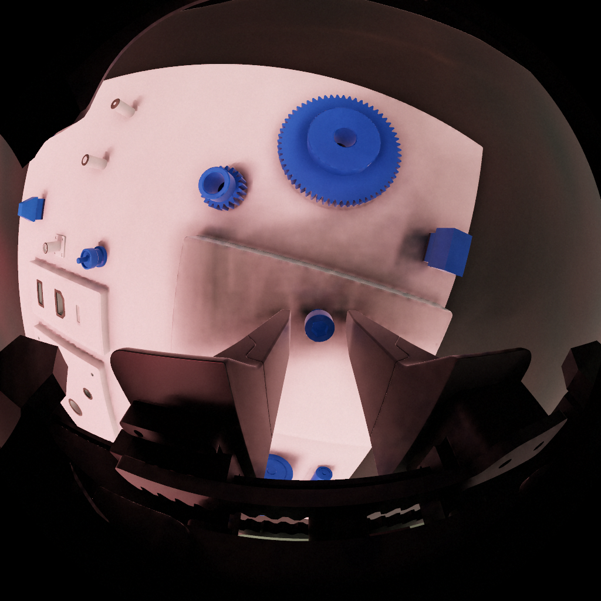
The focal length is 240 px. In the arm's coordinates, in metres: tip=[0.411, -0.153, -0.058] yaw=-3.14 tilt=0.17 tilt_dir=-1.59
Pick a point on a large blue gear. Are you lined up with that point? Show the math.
Large blue gear: pixel (343, 172)
Where the gripper would land: (316, 309)
Gap right in the picture ≈ 0.010 m
Gap up in the picture ≈ 0.069 m
Picture right, in the arm's axes = (cos(yaw), sin(yaw)) = (cos(-3.14), sin(-3.14)) = (-1.000, -0.002)
Picture up, in the arm's axes = (-sin(yaw), cos(yaw)) = (0.002, -1.000)
Move = gap right × picture right + gap up × picture up = 0.010 × (-1.000, -0.002) + 0.069 × (0.002, -1.000) = (-0.010, -0.069) m
New position = tip + move = (0.411, -0.153) + (-0.010, -0.069) = (0.401, -0.222) m
Distance to move = √((-0.010)² + (-0.069)²) = 0.070 m
Lined up (within 0.02 m)? 0.070 ≥ 0.02, so no
